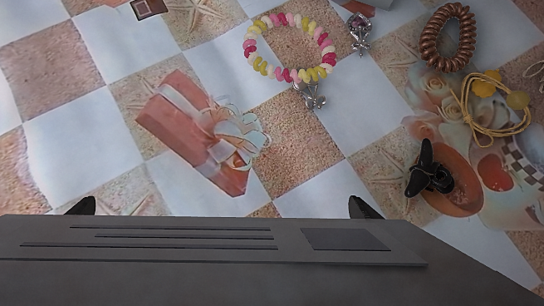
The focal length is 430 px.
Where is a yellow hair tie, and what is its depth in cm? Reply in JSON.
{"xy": [482, 84], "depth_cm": 32.4}
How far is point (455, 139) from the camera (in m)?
0.314
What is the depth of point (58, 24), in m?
0.339
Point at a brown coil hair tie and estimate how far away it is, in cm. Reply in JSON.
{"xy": [448, 10], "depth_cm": 33.5}
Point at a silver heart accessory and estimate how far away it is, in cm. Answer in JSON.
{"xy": [367, 27], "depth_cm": 33.9}
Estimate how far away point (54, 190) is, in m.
0.299
